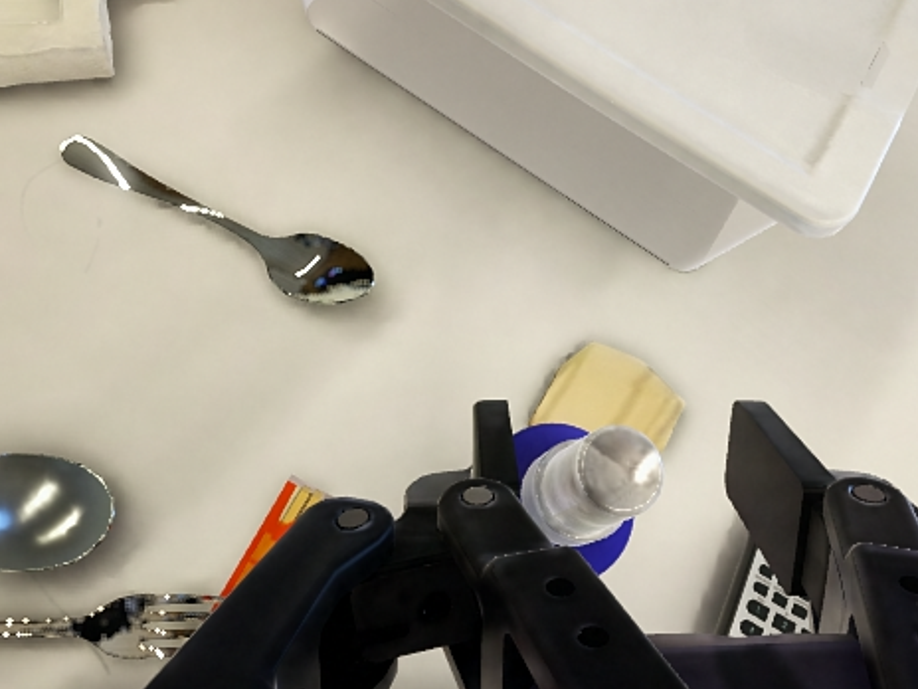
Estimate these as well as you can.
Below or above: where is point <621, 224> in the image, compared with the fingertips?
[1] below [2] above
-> [2]
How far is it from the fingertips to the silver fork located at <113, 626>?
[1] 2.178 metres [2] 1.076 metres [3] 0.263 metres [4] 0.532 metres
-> [3]
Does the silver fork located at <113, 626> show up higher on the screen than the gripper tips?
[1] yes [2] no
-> [2]
